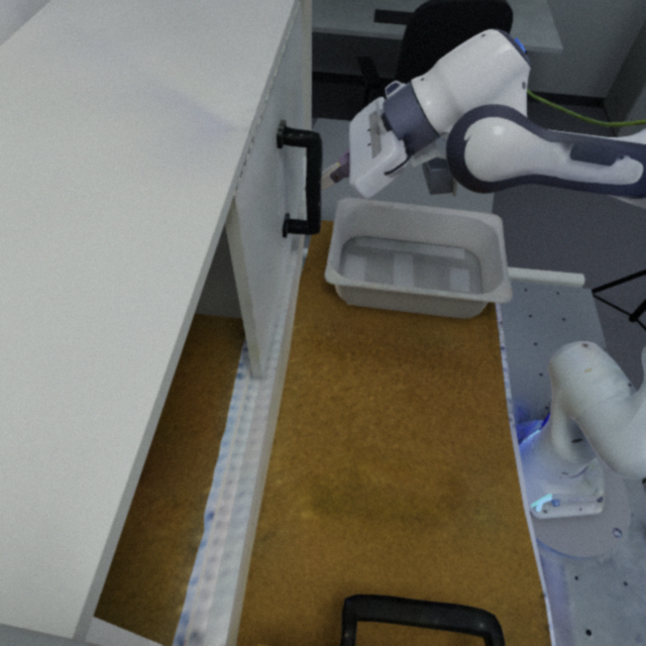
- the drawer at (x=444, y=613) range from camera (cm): 67
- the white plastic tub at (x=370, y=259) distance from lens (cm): 127
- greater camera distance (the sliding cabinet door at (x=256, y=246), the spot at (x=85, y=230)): sliding cabinet door at (x=256, y=246)
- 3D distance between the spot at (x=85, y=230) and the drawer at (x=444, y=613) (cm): 65
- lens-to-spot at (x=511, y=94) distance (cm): 66
